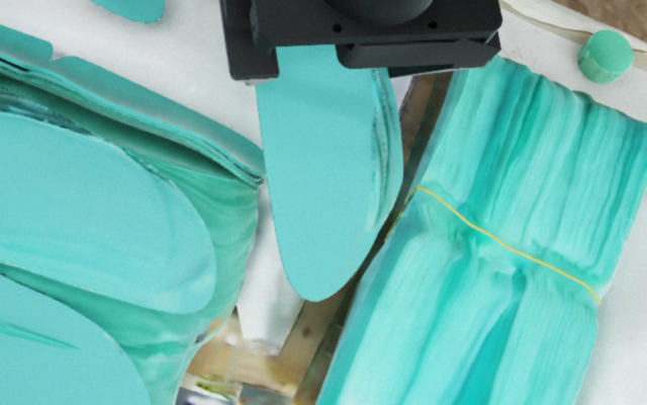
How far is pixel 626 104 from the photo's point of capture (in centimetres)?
63.8

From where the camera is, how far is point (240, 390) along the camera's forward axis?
1.713 ft

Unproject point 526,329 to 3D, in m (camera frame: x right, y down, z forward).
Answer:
(0.105, 0.066, 0.510)

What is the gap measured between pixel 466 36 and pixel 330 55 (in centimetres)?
10.7

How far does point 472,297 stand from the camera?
1.669 ft

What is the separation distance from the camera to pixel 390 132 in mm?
488

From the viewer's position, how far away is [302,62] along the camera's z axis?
0.489 m

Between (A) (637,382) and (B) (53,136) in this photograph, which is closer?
(B) (53,136)

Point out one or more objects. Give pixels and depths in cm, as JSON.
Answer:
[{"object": "green bottle cap", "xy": [604, 53], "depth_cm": 62.3}]

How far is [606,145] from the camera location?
1.797ft

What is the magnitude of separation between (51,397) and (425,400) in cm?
18.2

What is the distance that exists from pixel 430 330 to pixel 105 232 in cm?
16.9

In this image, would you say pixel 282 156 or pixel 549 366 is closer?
pixel 282 156

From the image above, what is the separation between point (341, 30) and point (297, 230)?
0.113 metres

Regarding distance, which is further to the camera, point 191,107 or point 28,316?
point 191,107

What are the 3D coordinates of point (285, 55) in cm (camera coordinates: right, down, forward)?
(-1.9, -7.3, 48.8)

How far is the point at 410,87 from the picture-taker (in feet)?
1.962

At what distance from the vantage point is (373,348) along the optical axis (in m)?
0.491
